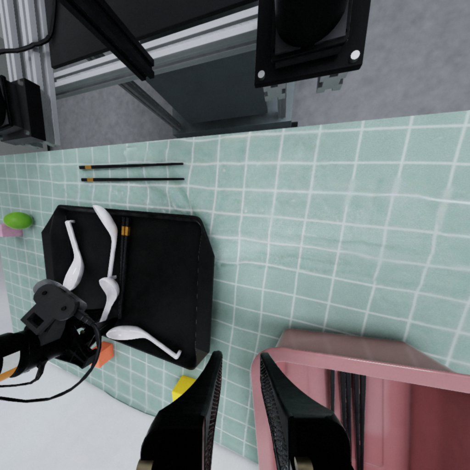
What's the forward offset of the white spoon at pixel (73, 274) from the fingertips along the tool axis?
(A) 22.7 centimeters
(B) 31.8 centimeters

A

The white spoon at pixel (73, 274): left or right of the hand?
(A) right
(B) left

B

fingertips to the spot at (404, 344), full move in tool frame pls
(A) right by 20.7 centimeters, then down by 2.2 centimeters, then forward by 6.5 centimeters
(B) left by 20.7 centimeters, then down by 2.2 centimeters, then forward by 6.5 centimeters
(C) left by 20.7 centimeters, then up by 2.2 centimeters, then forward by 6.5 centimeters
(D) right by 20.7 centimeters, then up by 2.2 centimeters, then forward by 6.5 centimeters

A

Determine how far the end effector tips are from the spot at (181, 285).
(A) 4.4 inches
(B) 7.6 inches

B

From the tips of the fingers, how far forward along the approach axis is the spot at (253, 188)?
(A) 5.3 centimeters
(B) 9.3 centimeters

B

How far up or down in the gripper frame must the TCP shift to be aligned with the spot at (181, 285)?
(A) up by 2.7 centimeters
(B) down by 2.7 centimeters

A

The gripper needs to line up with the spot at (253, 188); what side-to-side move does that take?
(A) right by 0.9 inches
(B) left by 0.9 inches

A

